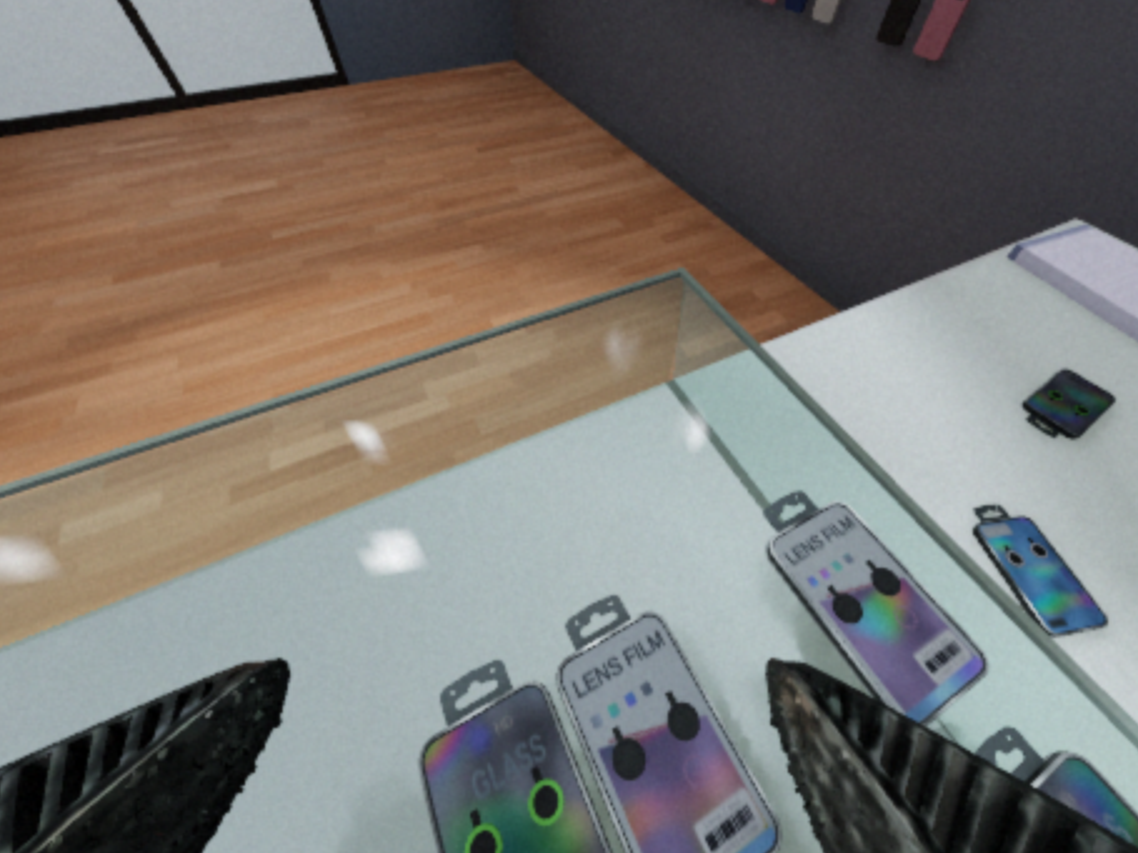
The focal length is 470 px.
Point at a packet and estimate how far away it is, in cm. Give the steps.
Pixel: (508, 761)
Endpoints: (430, 815), (574, 759)
Apparent size = sqrt((574 - 430)**2 + (815 - 759)**2) = 155 px
Real size ~ 5.6 cm
Depth = focal length * real size / apparent size = 470 * 5.6 / 155 = 17.0 cm
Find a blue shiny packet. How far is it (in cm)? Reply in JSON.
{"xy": [1076, 609], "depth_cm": 37.0}
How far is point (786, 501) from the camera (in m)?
0.259
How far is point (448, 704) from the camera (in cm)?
19.9
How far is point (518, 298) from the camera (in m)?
1.784
